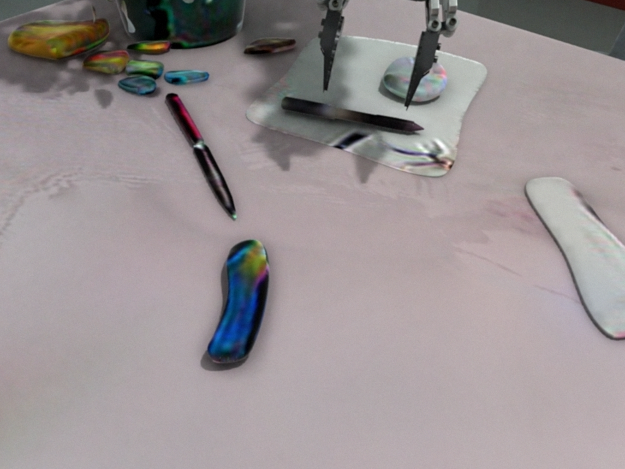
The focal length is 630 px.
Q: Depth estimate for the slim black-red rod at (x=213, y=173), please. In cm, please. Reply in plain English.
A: The camera is 53.8 centimeters from the slim black-red rod at (x=213, y=173).
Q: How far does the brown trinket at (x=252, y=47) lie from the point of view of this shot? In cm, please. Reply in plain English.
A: The depth is 71.4 centimeters.
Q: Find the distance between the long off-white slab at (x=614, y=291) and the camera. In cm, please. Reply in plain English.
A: It's 44.9 centimeters away.
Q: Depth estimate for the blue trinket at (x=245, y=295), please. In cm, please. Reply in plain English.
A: It's 41.7 centimeters away.
